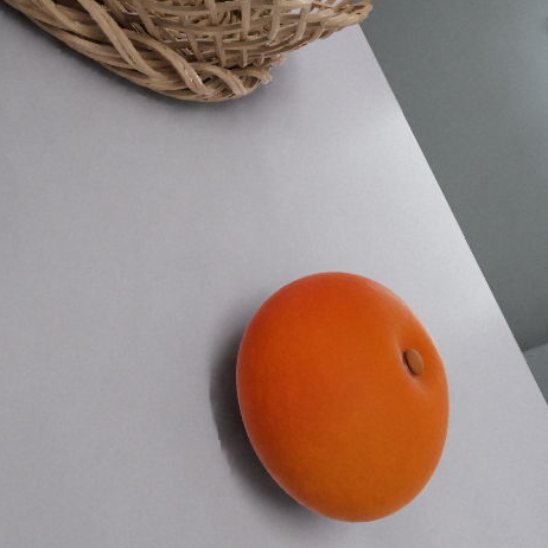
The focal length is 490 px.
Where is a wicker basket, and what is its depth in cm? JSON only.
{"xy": [129, 6], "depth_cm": 17.6}
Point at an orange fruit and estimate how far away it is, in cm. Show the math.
Pixel: (369, 438)
Edge pixels: (304, 276), (384, 517)
Apparent span = sqrt((384 - 304)^2 + (517 - 276)^2) = 254 px
Actual span: about 6.8 cm
Depth = focal length * actual span / apparent span = 490 * 6.8 / 254 = 13.1 cm
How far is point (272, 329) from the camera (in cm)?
13.3
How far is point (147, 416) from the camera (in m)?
0.130
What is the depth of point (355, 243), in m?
0.262
